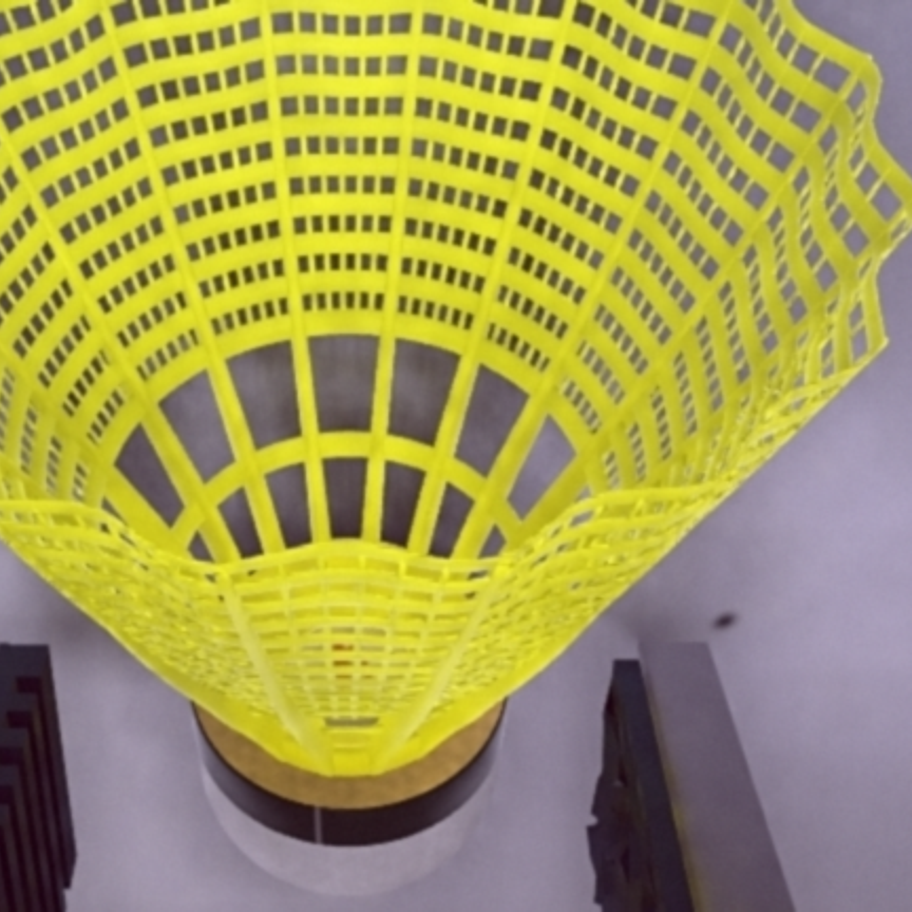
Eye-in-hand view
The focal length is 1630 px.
how much further forward from the fingertips to the point at (887,374)
Answer: 1.9 centimetres
Please say distance from gripper finger tip until the point at (900,739).
(1) 1.4 centimetres
(2) 12.8 centimetres
(3) 6.2 centimetres
(4) 3.0 centimetres
Answer: (3) 6.2 centimetres
Quick one: is the point at (887,374) leftward of the tool tip?
(1) No
(2) Yes
Answer: (1) No
